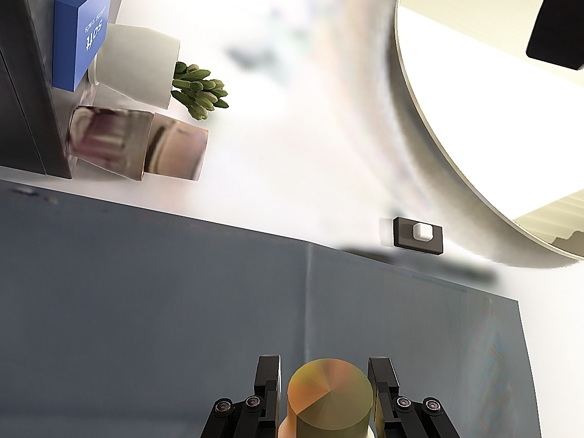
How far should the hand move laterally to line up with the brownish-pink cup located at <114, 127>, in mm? Left 168 millimetres.
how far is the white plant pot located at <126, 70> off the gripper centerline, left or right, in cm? Left 16.5 centimetres.
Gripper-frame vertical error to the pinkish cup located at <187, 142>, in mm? Up 48 millimetres.
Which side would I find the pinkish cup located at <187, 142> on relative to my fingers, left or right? Left.
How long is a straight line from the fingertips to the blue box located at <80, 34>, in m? 0.273 metres.
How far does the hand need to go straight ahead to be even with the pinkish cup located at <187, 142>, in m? 0.267 metres.
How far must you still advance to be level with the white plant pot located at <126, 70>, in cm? 28.6 centimetres.
